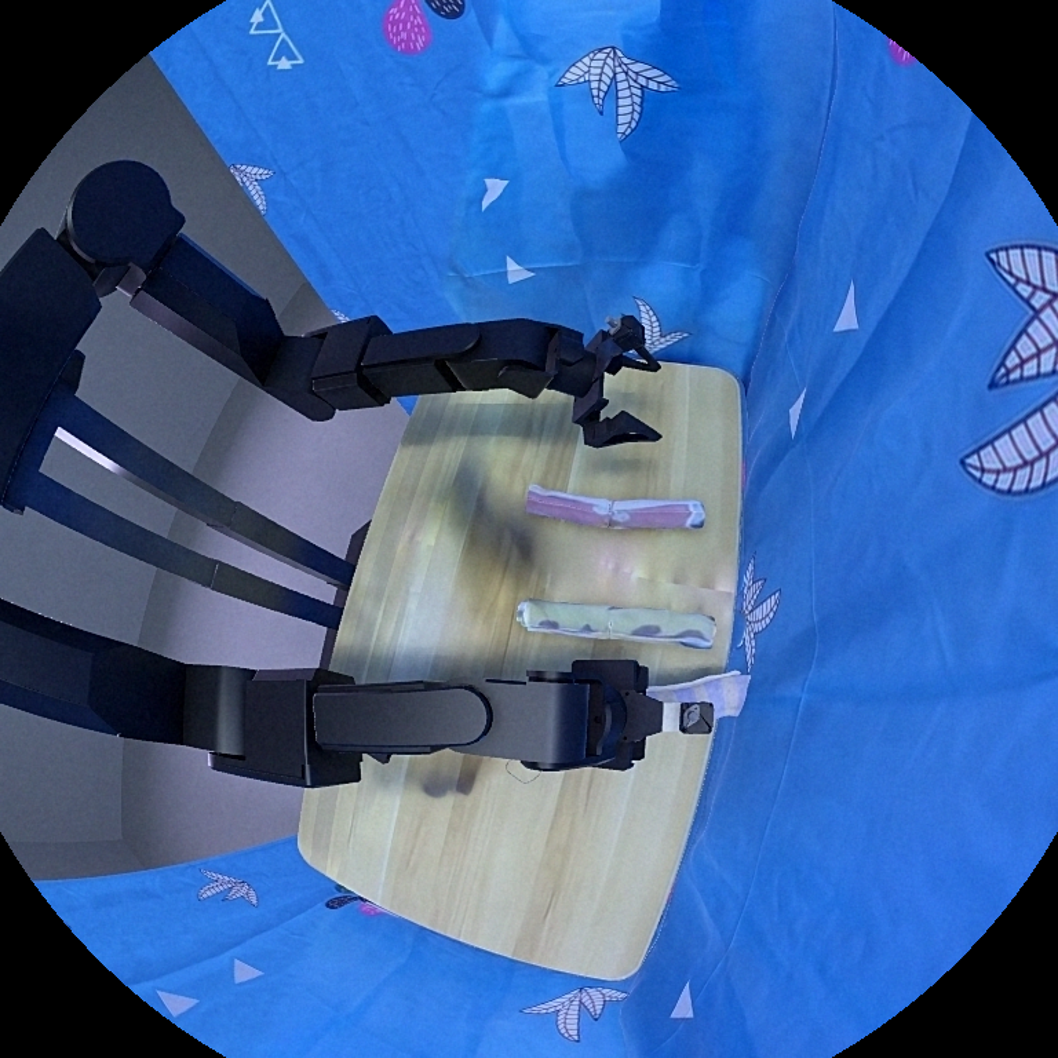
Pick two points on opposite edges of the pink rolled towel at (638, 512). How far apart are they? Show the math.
True size ~ 25.4 cm
Opposite edges: (526, 502), (703, 519)
Apparent size = sqrt((703 - 526)**2 + (519 - 502)**2) = 178 px
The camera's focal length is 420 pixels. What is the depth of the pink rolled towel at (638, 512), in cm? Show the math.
Depth = focal length * true size / apparent size = 420 * 25.4 / 178 = 59.9 cm
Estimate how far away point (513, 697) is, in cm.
27.7
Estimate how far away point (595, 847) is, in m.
0.44
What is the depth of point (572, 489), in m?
0.64
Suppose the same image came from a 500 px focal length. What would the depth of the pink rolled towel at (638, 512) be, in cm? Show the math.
Depth = focal length * true size / apparent size = 500 * 25.4 / 178 = 71.3 cm
